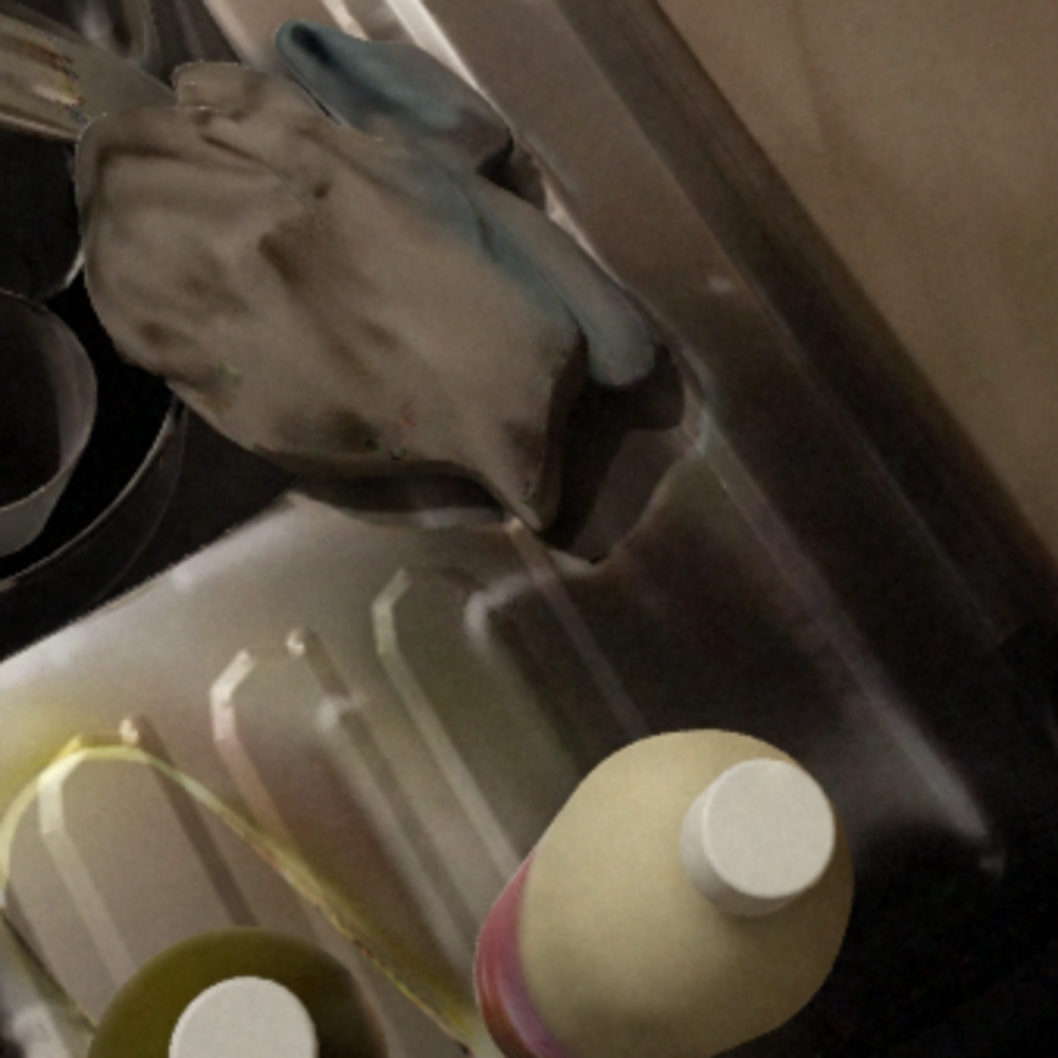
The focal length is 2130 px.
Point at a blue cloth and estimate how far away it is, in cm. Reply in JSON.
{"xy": [621, 339], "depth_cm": 77.4}
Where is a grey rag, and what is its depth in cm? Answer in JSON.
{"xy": [305, 286], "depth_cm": 73.6}
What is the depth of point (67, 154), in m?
0.803
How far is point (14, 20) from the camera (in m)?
0.812
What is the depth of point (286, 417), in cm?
73.4
